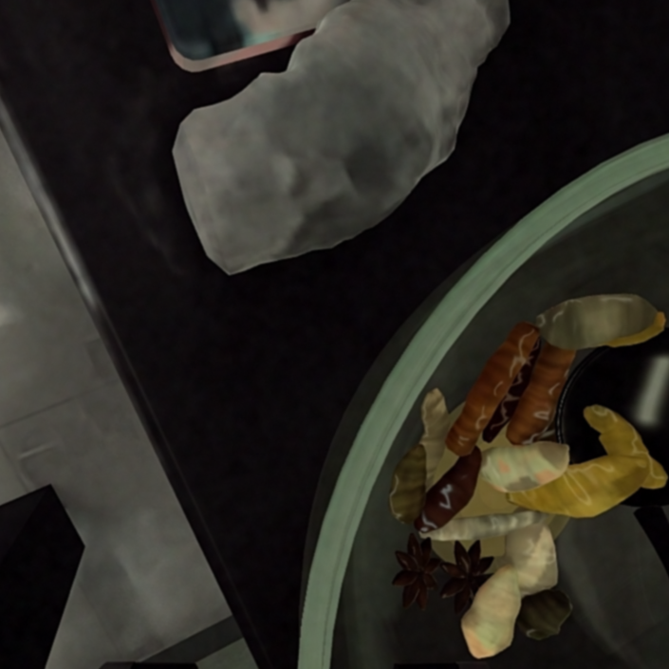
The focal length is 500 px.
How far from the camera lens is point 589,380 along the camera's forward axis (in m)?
0.186

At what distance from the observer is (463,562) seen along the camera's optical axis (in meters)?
0.178

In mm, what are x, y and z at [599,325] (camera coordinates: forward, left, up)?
(164, -83, 2)

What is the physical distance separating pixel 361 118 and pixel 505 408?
0.105 m

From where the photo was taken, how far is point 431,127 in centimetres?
14.4

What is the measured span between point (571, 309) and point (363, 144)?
85 mm

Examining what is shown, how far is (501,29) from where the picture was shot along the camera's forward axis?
0.160 metres

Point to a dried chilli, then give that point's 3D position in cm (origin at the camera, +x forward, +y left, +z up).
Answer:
(439,499), at (17.0, -3.7, -5.8)

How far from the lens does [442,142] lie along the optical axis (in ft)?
0.495

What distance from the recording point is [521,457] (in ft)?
0.559

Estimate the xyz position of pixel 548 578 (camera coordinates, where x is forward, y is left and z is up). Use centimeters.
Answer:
(18.2, -8.1, -9.2)

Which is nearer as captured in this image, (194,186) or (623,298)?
(194,186)

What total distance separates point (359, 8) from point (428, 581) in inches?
6.78

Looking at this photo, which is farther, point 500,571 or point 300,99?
point 500,571

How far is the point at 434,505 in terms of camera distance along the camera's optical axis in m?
0.170

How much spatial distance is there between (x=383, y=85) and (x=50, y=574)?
838 millimetres

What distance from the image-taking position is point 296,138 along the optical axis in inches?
5.24

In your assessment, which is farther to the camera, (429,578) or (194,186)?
(429,578)
